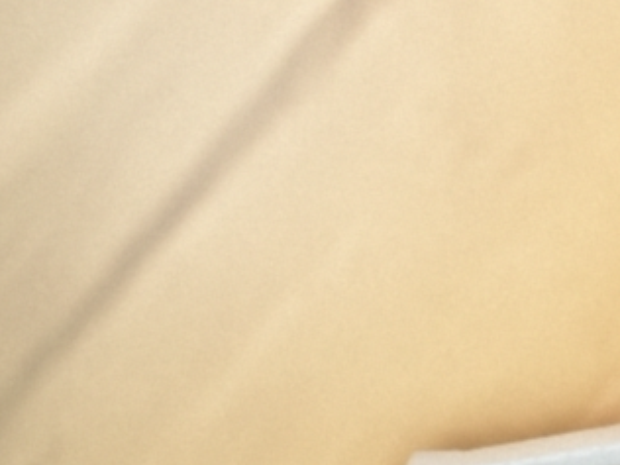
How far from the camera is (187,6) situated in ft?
0.451

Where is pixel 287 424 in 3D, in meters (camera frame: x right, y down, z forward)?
(-0.001, 0.013, 0.139)

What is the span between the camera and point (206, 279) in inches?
5.46

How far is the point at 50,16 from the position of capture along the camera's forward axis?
0.456 ft

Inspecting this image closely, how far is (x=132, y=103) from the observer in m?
0.139

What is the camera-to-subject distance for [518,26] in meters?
0.135

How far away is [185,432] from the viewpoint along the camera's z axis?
0.140m

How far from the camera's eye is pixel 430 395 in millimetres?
137

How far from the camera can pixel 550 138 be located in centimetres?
13.5

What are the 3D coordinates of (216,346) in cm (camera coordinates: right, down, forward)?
(-0.6, 0.8, 13.9)

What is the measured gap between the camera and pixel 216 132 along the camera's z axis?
0.138 m
